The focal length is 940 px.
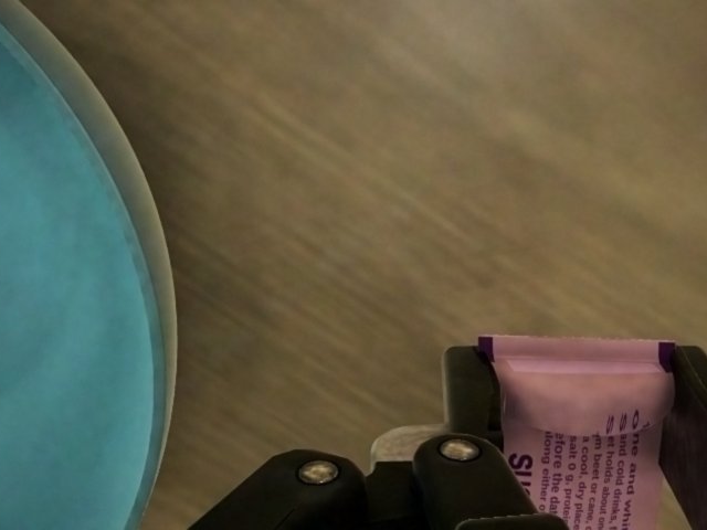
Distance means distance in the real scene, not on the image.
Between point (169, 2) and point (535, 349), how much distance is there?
0.372 ft

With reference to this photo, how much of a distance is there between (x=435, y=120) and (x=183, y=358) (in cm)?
8.7

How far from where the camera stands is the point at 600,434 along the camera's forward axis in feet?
0.486

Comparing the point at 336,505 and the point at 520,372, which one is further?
the point at 520,372

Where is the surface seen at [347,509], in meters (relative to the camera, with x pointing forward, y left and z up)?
(0.113, 0.001, -0.030)

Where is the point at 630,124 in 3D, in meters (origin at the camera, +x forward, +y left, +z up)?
(0.213, -0.063, 0.032)

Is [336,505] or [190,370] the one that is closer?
[336,505]

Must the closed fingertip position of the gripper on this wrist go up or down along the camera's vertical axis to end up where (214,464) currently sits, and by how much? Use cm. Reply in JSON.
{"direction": "down", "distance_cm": 3.0}

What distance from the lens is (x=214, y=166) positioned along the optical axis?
0.723 ft

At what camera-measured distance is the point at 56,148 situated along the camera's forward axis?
0.699 ft

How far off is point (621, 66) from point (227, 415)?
12.9 cm

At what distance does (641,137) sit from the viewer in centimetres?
21.4

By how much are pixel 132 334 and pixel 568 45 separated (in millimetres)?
118

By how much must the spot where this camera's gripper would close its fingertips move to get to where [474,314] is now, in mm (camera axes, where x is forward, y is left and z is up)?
(62, 8, 11)

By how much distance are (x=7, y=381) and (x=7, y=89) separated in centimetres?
7.5

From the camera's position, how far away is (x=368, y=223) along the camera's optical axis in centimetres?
22.3

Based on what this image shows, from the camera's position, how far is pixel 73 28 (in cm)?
21.1

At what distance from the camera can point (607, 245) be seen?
22.2 centimetres

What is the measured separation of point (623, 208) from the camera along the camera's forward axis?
0.719 ft

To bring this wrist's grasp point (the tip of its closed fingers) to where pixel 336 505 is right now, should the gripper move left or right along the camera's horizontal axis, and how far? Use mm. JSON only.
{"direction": "left", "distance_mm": 40}

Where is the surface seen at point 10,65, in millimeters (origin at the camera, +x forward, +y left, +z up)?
(203, 75, 43)

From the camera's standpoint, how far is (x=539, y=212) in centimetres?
22.1

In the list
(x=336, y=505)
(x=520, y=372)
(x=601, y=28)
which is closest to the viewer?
(x=336, y=505)

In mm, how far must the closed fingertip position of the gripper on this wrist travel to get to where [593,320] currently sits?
65

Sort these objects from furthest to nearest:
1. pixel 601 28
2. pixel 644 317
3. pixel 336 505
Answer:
pixel 644 317, pixel 601 28, pixel 336 505
